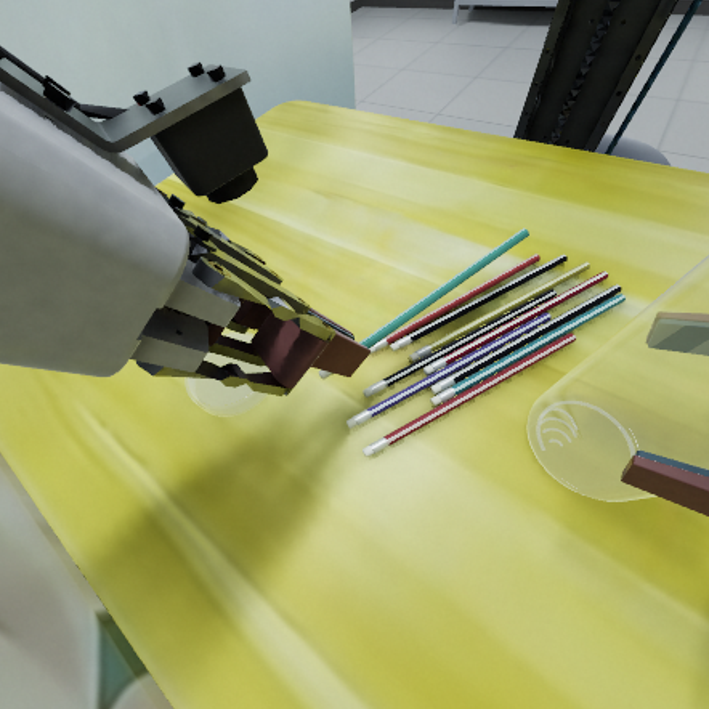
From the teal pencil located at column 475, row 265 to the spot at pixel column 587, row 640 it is 0.213 m.
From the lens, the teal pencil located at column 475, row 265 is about 0.211 m away.
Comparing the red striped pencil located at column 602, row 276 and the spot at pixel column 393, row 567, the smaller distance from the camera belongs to the spot at pixel column 393, row 567.
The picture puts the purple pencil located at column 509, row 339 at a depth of 0.239 m.
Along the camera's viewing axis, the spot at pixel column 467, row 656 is 0.154 m out.
